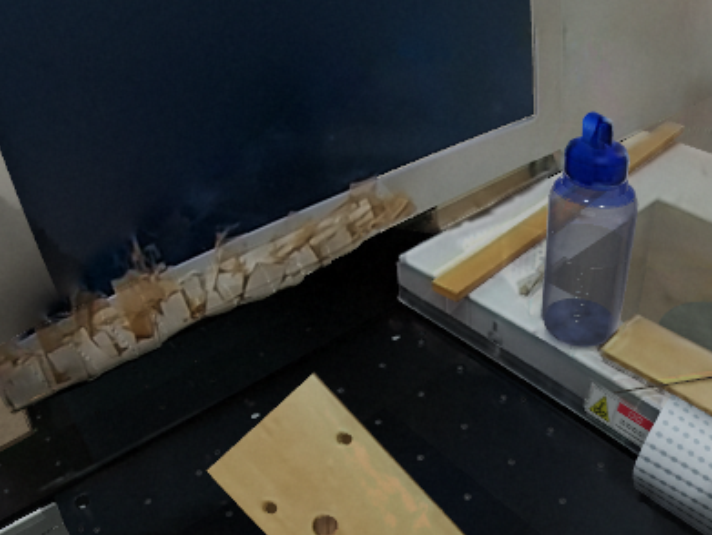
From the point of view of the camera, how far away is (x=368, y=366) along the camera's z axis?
877 mm

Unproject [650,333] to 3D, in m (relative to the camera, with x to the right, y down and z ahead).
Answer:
(0.357, 0.072, 0.687)

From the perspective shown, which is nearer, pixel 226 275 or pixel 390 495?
pixel 390 495

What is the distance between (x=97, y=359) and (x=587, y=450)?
598 millimetres

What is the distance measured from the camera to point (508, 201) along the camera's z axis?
1038 millimetres

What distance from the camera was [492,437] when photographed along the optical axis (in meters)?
0.740

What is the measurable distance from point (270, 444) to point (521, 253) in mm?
610

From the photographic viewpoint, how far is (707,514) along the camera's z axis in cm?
53.2

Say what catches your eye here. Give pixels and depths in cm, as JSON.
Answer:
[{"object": "white dotted sheet", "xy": [698, 486], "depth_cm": 54.0}, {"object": "rough tan strip", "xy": [173, 295], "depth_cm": 69.4}, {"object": "blue water bottle", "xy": [592, 221], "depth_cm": 60.9}]

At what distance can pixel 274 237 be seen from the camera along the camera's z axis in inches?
30.38

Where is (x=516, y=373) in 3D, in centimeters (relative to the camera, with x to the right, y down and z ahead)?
(21.3, 13.7, 79.2)

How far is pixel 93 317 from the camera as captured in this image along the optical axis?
646 mm

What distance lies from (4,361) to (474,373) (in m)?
0.604

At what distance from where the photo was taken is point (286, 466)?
0.366 meters

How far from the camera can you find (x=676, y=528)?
1.930ft

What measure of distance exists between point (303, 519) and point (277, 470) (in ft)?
0.116
